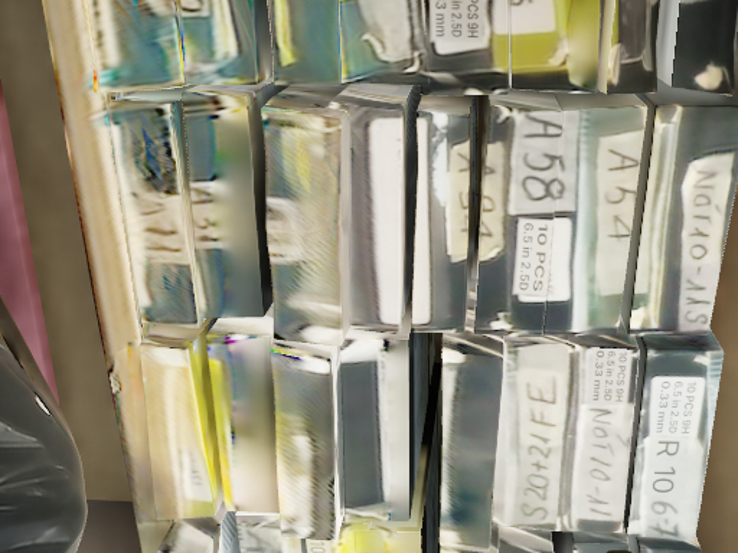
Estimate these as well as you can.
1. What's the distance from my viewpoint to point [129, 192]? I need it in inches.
14.7in or so.
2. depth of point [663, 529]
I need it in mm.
About 384mm.
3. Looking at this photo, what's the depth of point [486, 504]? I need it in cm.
The camera is 37.5cm from point [486, 504].
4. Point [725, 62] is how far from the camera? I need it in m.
That's 0.316m.
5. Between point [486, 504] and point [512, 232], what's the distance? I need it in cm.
About 12.0cm, straight-line.
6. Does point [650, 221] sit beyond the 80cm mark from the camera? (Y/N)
N.
